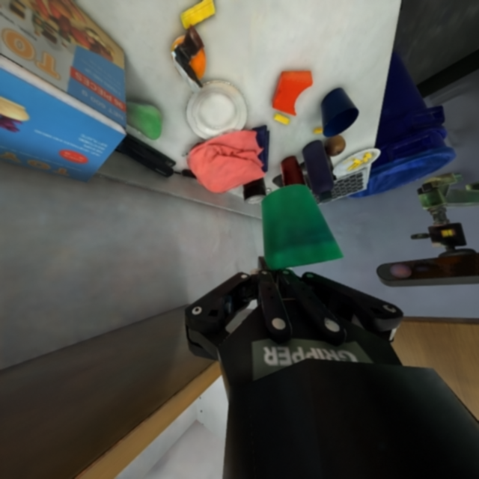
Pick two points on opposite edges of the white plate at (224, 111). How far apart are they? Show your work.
Actual span: about 14.8 cm
Endpoints: (186, 117), (246, 100)
Apparent span = sqrt((246 - 186)^2 + (117 - 100)^2) = 62 px
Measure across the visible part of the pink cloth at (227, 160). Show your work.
Actual span: about 23.8 cm
Endpoints: (194, 174), (261, 147)
Apparent span = sqrt((261 - 194)^2 + (174 - 147)^2) = 72 px
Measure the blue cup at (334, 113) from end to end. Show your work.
Actual span: about 10.1 cm
Endpoints: (323, 98), (345, 129)
Apparent span = sqrt((345 - 323)^2 + (129 - 98)^2) = 38 px
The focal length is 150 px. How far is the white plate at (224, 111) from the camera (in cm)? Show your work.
Depth = focal length * actual span / apparent span = 150 * 14.8 / 62 = 35.8 cm
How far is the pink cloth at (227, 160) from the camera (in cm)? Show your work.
Depth = focal length * actual span / apparent span = 150 * 23.8 / 72 = 49.6 cm
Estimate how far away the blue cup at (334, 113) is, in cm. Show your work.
Depth = focal length * actual span / apparent span = 150 * 10.1 / 38 = 39.9 cm
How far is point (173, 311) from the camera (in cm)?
42.6
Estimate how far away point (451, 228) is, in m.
0.20
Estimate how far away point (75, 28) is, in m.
0.20
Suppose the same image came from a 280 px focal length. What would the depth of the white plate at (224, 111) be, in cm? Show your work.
Depth = focal length * actual span / apparent span = 280 * 14.8 / 62 = 66.8 cm
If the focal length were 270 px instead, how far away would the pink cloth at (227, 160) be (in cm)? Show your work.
Depth = focal length * actual span / apparent span = 270 * 23.8 / 72 = 89.2 cm
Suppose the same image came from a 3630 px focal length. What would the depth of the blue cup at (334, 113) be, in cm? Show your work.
Depth = focal length * actual span / apparent span = 3630 * 10.1 / 38 = 964.8 cm
